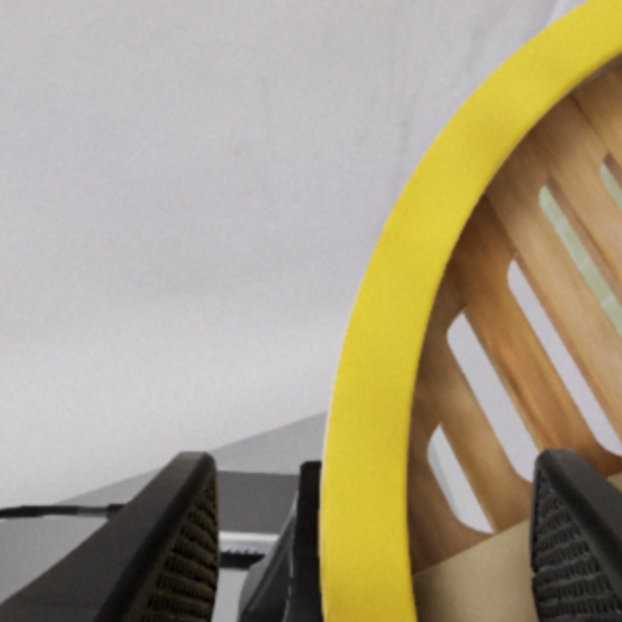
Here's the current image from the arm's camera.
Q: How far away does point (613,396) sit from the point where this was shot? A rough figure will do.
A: Around 13 cm.
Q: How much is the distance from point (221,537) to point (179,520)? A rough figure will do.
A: Approximately 17 cm.
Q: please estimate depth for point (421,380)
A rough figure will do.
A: Around 13 cm.
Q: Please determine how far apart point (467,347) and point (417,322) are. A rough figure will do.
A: Close to 104 cm.
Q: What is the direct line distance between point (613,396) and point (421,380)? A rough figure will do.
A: Roughly 3 cm.
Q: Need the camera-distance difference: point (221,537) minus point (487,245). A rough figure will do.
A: It's 12 cm deeper.
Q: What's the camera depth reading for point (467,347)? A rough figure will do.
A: Depth: 113 cm.
